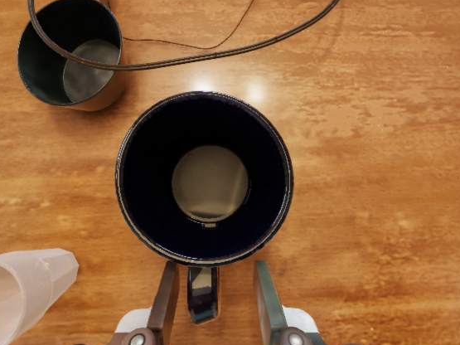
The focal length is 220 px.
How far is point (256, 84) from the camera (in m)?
0.21
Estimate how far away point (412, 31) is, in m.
0.22
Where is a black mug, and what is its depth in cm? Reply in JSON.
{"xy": [186, 153], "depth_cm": 19.6}
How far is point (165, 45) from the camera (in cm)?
21.8
